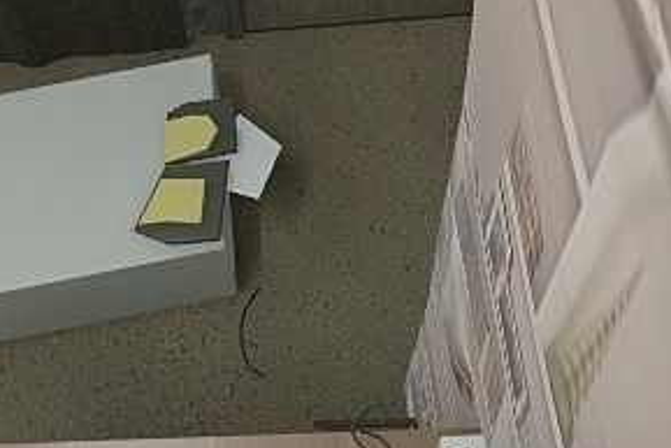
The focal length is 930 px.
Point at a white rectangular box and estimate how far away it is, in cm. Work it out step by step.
Location: (87, 237)
Endpoints: (44, 86), (90, 322)
Size in pixels = sqrt((90 - 44)**2 + (322 - 86)**2) = 240 px
Actual size ~ 54.8 cm
Depth = focal length * actual size / size in pixels = 930 * 54.8 / 240 = 212.3 cm
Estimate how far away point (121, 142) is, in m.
2.051
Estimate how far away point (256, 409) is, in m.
2.033
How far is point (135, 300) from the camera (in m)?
2.080
